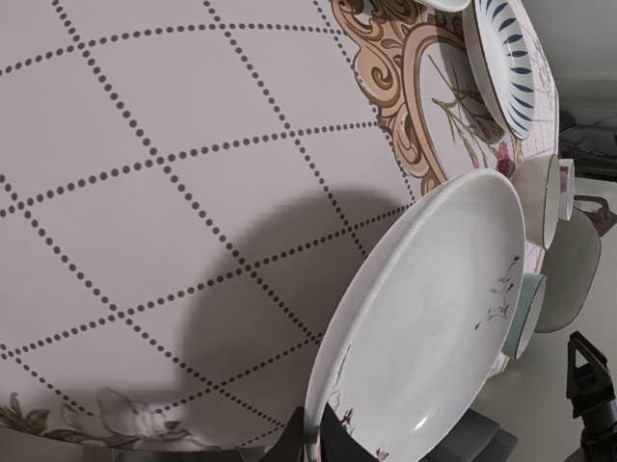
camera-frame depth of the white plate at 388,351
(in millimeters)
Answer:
149
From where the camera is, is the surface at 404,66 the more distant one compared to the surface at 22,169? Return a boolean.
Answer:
True
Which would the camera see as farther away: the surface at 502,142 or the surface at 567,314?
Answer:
surface at 567,314
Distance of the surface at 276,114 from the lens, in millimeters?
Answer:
132
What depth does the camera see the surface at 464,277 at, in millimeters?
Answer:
183
